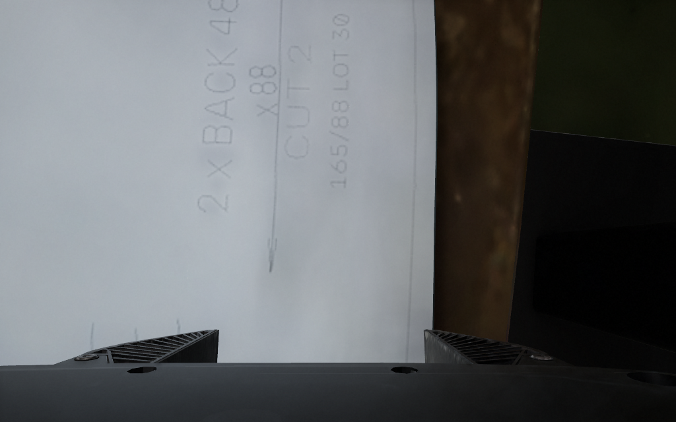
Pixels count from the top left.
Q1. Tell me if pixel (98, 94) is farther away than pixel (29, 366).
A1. yes

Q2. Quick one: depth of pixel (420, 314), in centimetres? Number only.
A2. 20.5

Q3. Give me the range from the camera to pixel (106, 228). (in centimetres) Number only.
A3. 21.3

